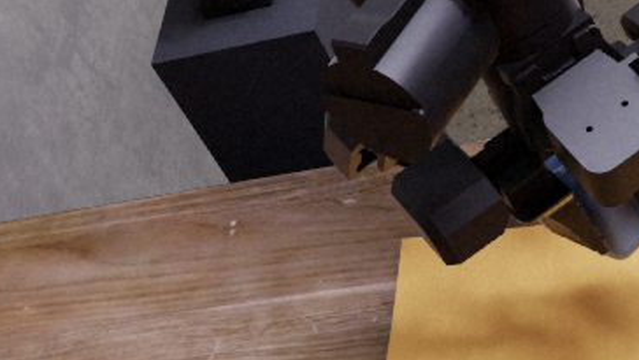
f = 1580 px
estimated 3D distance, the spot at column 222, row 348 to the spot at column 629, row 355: 271mm
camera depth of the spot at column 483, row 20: 678mm
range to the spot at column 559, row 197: 760mm
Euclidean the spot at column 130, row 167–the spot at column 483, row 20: 1404mm
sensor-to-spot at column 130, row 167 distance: 2045mm
